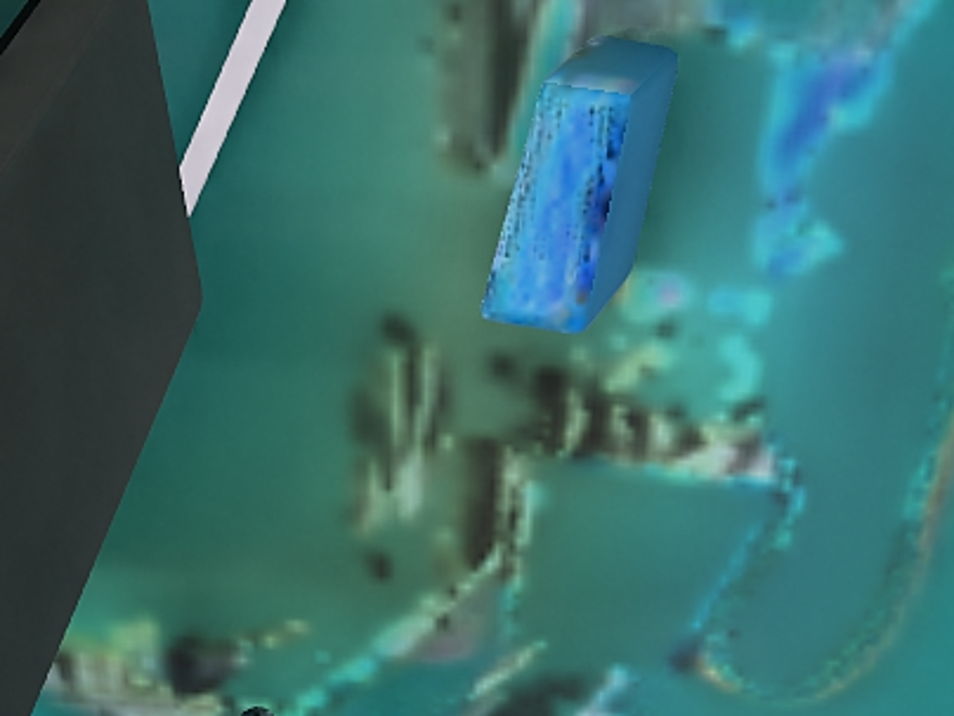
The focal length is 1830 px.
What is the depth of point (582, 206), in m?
0.23
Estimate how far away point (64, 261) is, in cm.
7.1
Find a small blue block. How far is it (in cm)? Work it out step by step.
Position in the image: (596, 225)
Edge pixels: (545, 327), (623, 40)
Size in the image = √((623 - 545)² + (327 - 40)²) = 297 px
True size ≈ 3.7 cm
Distance = focal length × true size / size in the image = 1830 × 3.7 / 297 = 22.8 cm
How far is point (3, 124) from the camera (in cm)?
6.8
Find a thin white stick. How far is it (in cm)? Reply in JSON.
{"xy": [201, 152], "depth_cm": 23.9}
